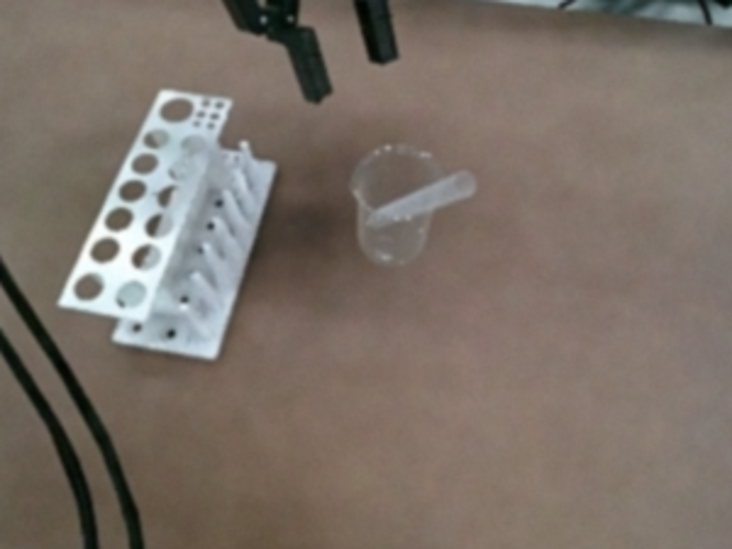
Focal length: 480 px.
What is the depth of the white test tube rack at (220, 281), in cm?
44.2
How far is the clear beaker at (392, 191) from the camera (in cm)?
46.0
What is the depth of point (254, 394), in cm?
43.3
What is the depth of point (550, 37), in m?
0.62
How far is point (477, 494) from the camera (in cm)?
39.6
